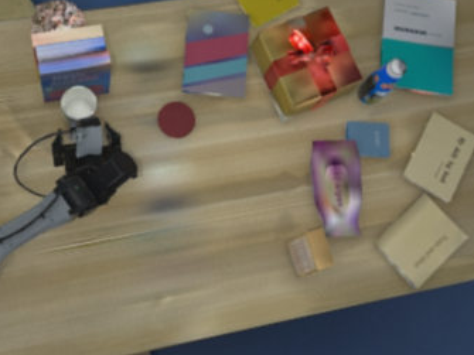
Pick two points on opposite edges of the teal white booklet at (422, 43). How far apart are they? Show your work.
Actual span ≈ 19.6 cm
Endpoints: (380, 41), (453, 45)
Span in the image = √((453 − 380)² + (45 − 41)²) = 73 px
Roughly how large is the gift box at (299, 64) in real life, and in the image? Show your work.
Actual span ≈ 22.1 cm
Endpoints: (263, 81), (346, 43)
Span in the image = √((346 − 263)² + (81 − 43)²) = 91 px
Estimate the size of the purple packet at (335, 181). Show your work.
Actual span ≈ 22.7 cm
Endpoints: (334, 140), (338, 235)
Span in the image = √((338 − 334)² + (235 − 140)²) = 95 px
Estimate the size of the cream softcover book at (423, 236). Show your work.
Actual span ≈ 18.5 cm
Endpoints: (393, 266), (446, 215)
Span in the image = √((446 − 393)² + (266 − 215)²) = 74 px
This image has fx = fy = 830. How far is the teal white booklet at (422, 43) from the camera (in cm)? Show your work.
Distance from the camera = focal length × actual span / span in the image = 830 × 19.6 / 73 = 222.8 cm
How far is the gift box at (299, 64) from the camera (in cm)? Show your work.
Distance from the camera = focal length × actual span / span in the image = 830 × 22.1 / 91 = 201.6 cm
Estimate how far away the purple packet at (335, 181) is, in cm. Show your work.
Distance from the camera = focal length × actual span / span in the image = 830 × 22.7 / 95 = 198.3 cm
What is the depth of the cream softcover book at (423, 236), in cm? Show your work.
Distance from the camera = focal length × actual span / span in the image = 830 × 18.5 / 74 = 207.5 cm
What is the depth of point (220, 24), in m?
2.044
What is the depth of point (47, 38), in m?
1.752
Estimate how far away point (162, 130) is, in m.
1.963
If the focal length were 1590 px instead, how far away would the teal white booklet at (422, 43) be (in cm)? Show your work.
Distance from the camera = focal length × actual span / span in the image = 1590 × 19.6 / 73 = 426.9 cm
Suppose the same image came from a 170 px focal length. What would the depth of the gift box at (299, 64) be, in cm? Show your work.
Distance from the camera = focal length × actual span / span in the image = 170 × 22.1 / 91 = 41.3 cm
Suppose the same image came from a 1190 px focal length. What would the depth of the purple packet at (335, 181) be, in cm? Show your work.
Distance from the camera = focal length × actual span / span in the image = 1190 × 22.7 / 95 = 284.3 cm
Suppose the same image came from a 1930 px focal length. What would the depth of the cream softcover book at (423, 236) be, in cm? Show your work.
Distance from the camera = focal length × actual span / span in the image = 1930 × 18.5 / 74 = 482.5 cm
